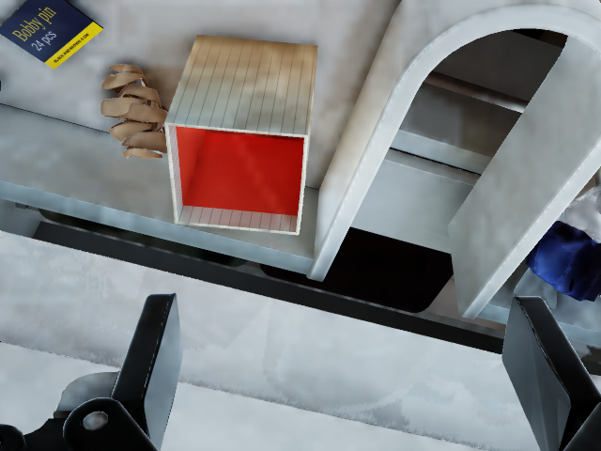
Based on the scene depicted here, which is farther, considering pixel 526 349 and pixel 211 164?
pixel 211 164

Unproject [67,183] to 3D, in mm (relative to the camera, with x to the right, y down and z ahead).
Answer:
(-143, -26, 381)

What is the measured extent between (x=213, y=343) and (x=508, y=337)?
19.8 cm

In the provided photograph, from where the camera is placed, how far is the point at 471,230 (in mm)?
436

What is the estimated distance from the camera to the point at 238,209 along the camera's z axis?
1.188ft

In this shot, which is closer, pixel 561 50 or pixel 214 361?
pixel 214 361

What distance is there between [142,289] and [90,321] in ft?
0.108

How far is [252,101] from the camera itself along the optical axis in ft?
1.052

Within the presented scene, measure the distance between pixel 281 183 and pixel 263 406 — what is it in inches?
5.73

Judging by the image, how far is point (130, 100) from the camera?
37.2 centimetres

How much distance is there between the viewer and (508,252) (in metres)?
0.376

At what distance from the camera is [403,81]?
0.299 meters

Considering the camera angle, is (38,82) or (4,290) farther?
(38,82)

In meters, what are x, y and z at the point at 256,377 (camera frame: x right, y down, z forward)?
(-0.023, 0.078, 0.322)

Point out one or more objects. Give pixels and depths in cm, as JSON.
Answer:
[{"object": "small dark printed card", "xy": [53, 35], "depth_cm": 36.7}, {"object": "box", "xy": [264, 86], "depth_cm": 33.0}, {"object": "tan hair clip", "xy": [130, 96], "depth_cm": 39.5}]

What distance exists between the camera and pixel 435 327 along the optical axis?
99.0 cm

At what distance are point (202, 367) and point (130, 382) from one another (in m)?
0.193

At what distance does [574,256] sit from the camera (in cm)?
40.7
